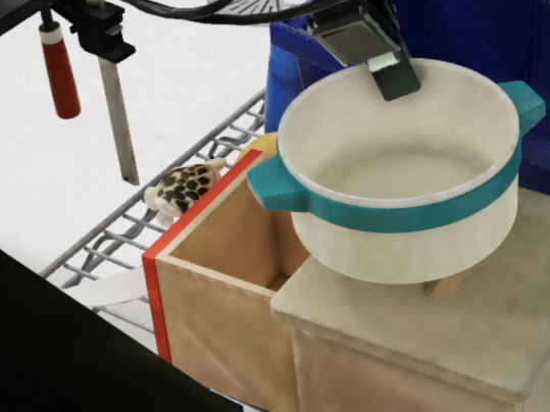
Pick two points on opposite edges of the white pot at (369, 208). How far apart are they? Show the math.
True size ≈ 12.9 cm
Opposite edges: (277, 132), (517, 202)
Size in the image = sqrt((517 - 277)^2 + (202 - 132)^2) = 250 px
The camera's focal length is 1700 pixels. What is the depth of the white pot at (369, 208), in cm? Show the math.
Depth = focal length * true size / size in the image = 1700 * 12.9 / 250 = 87.7 cm
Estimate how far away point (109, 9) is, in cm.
137.1
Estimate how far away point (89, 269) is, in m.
1.14
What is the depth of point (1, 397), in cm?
66.3
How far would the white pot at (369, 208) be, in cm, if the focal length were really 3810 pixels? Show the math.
Depth = focal length * true size / size in the image = 3810 * 12.9 / 250 = 196.6 cm
